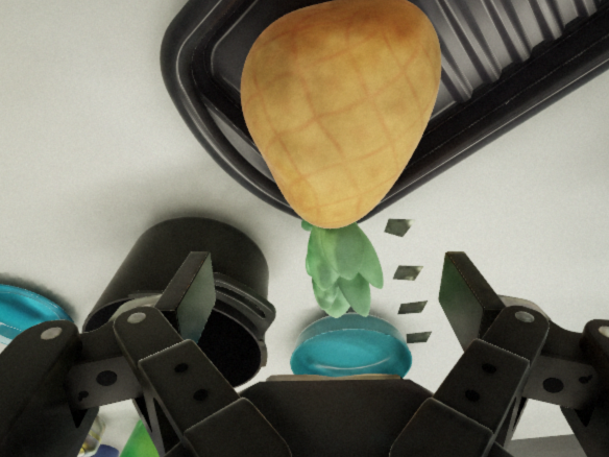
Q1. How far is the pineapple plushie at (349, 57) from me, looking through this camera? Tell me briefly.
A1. 144 mm from the camera.

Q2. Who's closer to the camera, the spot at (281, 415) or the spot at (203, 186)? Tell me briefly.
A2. The spot at (281, 415), by the look of it.

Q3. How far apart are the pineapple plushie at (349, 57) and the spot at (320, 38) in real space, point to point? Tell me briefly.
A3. ~14 mm

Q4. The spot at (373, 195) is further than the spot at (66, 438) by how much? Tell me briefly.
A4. 82 mm.

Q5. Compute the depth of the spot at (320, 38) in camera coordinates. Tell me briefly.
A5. 148 mm, roughly.

